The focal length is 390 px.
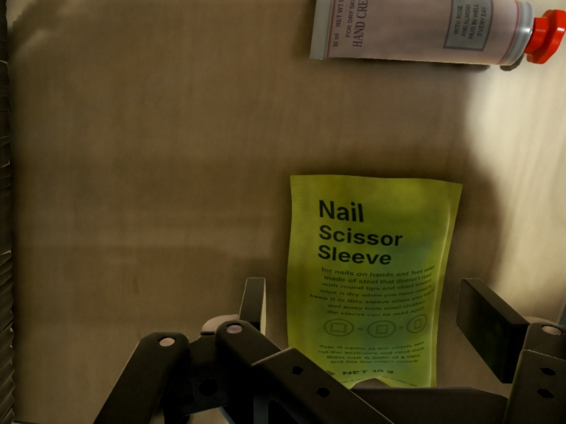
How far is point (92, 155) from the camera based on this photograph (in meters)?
0.154

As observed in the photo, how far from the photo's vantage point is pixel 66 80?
0.481ft

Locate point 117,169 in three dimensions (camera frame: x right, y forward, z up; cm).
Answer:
(-6.6, 15.5, 1.7)

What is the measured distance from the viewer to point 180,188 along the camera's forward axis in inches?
6.17

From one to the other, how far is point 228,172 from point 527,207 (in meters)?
0.122

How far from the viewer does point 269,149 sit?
15.3cm

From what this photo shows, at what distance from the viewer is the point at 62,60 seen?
0.145 meters

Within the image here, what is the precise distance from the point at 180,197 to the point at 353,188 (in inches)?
2.72

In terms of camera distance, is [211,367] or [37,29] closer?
[211,367]

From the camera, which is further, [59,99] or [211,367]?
[59,99]

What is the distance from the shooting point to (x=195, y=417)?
0.605 feet

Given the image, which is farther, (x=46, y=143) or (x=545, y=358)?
(x=46, y=143)

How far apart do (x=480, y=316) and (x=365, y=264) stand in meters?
0.045

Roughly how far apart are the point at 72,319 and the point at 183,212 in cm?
7.1

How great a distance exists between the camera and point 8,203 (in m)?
0.156

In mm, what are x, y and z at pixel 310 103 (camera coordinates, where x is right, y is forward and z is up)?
(11, 148, 42)

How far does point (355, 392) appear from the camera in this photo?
0.300 ft
